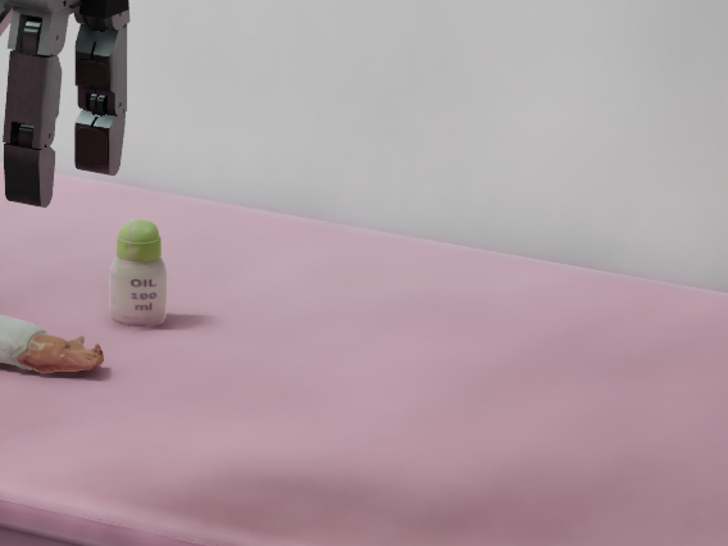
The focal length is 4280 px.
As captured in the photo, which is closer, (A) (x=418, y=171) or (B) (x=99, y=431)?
(B) (x=99, y=431)

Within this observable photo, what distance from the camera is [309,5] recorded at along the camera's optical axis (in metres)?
4.317

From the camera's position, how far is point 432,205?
169.81 inches

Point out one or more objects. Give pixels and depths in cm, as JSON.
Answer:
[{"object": "white bottle", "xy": [139, 303], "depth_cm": 400.5}]

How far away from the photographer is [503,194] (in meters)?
4.273

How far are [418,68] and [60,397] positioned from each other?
2.114 ft

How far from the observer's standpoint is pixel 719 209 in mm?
4170

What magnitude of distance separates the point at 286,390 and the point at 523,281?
1.366ft

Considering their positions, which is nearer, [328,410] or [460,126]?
[328,410]

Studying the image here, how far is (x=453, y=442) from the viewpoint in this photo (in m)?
3.744

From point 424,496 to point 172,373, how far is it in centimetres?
37.2

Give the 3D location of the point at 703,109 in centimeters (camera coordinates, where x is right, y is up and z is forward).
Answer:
(32.8, 15.8, 415.0)

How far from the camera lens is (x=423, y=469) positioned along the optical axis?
367.7cm

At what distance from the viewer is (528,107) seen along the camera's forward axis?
4.235 m

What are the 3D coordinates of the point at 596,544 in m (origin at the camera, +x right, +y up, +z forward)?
(0.191, -0.223, 3.524)

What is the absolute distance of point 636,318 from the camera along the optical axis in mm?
4096

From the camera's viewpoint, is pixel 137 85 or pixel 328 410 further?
pixel 137 85

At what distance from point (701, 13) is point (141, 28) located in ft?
2.049
